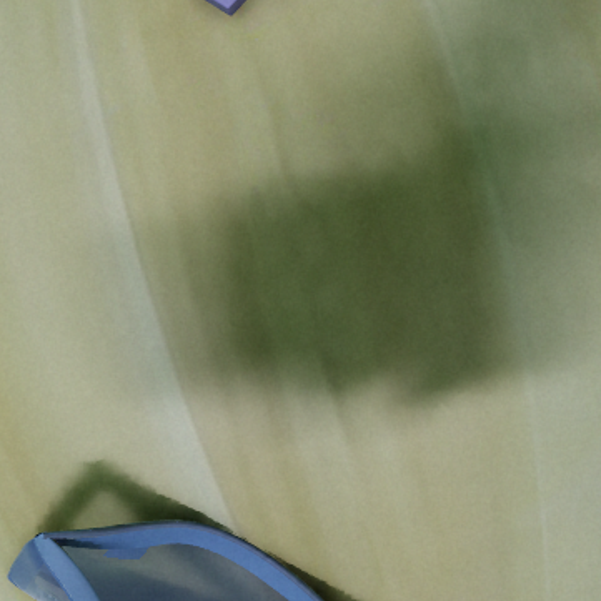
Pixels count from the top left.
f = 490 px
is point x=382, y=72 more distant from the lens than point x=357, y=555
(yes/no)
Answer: No
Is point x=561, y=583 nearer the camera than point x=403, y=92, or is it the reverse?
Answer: That would be point x=403, y=92.
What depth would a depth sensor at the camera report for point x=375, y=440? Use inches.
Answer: The depth is 8.0 inches.
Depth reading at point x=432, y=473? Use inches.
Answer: Approximately 8.1 inches.
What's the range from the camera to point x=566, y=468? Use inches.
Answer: Roughly 8.0 inches from the viewpoint.
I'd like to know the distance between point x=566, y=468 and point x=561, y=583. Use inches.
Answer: Somewhere around 3.0 inches.
